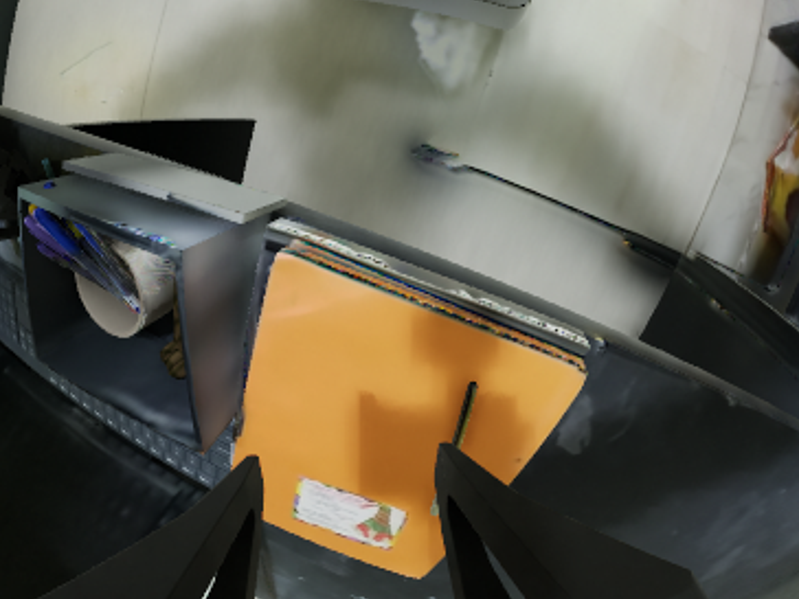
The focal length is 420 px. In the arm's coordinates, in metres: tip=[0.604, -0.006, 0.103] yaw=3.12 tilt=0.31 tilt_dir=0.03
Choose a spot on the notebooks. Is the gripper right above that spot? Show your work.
Notebooks: pixel (477, 299)
Spot straight below the gripper: (417, 287)
Gap right in the image ~ 0.034 m
Gap up in the image ~ -0.004 m
Image right, in the arm's axes = (cos(yaw), sin(yaw)) = (cos(3.12), sin(3.12)) = (-1.000, 0.022)
Image up, in the arm's axes = (-sin(yaw), cos(yaw)) = (-0.022, -1.000)
Move = gap right * image right + gap up * image up = 0.034 * (-1.000, 0.022) + (-0.004) * (-0.022, -1.000) = (-0.034, 0.005) m
Target = tip + move = (0.604, -0.006) + (-0.034, 0.005) = (0.570, -0.001) m
Length of the move = sqrt((-0.034)**2 + 0.005**2) = 0.034 m
Lined up (within 0.02 m)? 0.034 >= 0.02, so no
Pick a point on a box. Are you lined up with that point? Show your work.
Box: pixel (141, 213)
Spot straight below the gripper: (417, 287)
Gap right in the image ~ -0.164 m
Gap up in the image ~ 0.042 m
Image right, in the arm's axes = (cos(yaw), sin(yaw)) = (cos(3.12), sin(3.12)) = (-1.000, 0.022)
Image up, in the arm's axes = (-sin(yaw), cos(yaw)) = (-0.022, -1.000)
Move = gap right * image right + gap up * image up = -0.164 * (-1.000, 0.022) + 0.042 * (-0.022, -1.000) = (0.163, -0.046) m
Target = tip + move = (0.604, -0.006) + (0.163, -0.046) = (0.767, -0.052) m
Length of the move = sqrt(0.163**2 + (-0.046)**2) = 0.169 m
Lined up (within 0.02 m)? 0.169 >= 0.02, so no
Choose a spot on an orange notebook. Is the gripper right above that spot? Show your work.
Orange notebook: pixel (352, 407)
Spot straight below the gripper: (417, 287)
Gap right in the image ~ -0.035 m
Gap up in the image ~ -0.081 m
Image right, in the arm's axes = (cos(yaw), sin(yaw)) = (cos(3.12), sin(3.12)) = (-1.000, 0.022)
Image up, in the arm's axes = (-sin(yaw), cos(yaw)) = (-0.022, -1.000)
Move = gap right * image right + gap up * image up = -0.035 * (-1.000, 0.022) + (-0.081) * (-0.022, -1.000) = (0.037, 0.080) m
Target = tip + move = (0.604, -0.006) + (0.037, 0.080) = (0.641, 0.074) m
Length of the move = sqrt(0.037**2 + 0.080**2) = 0.088 m
Lined up (within 0.02 m)? 0.088 >= 0.02, so no
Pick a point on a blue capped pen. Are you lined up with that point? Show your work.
Blue capped pen: pixel (71, 251)
Spot straight below the gripper: (417, 287)
Gap right in the image ~ -0.246 m
Gap up in the image ~ 0.014 m
Image right, in the arm's axes = (cos(yaw), sin(yaw)) = (cos(3.12), sin(3.12)) = (-1.000, 0.022)
Image up, in the arm's axes = (-sin(yaw), cos(yaw)) = (-0.022, -1.000)
Move = gap right * image right + gap up * image up = -0.246 * (-1.000, 0.022) + 0.014 * (-0.022, -1.000) = (0.246, -0.019) m
Target = tip + move = (0.604, -0.006) + (0.246, -0.019) = (0.850, -0.025) m
Length of the move = sqrt(0.246**2 + (-0.019)**2) = 0.247 m
Lined up (within 0.02 m)? 0.247 >= 0.02, so no
